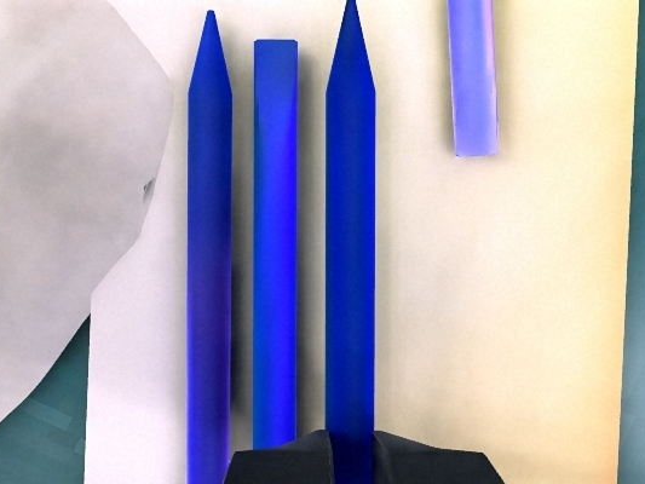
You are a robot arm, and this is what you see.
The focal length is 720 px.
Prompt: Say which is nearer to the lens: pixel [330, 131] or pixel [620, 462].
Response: Pretty sure it's pixel [330, 131].

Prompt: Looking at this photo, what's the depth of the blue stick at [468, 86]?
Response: Maybe 134 mm.

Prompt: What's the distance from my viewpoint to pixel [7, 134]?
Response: Its depth is about 128 mm.

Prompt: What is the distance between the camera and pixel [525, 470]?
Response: That's 142 mm.

